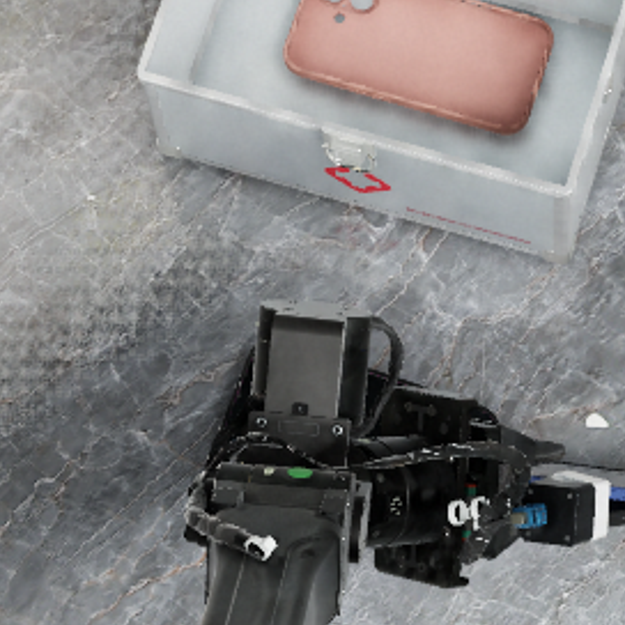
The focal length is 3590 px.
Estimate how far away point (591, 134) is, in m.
1.987
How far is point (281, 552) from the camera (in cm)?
170.7
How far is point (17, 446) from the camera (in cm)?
205.7
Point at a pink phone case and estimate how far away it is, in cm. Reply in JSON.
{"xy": [481, 60], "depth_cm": 211.7}
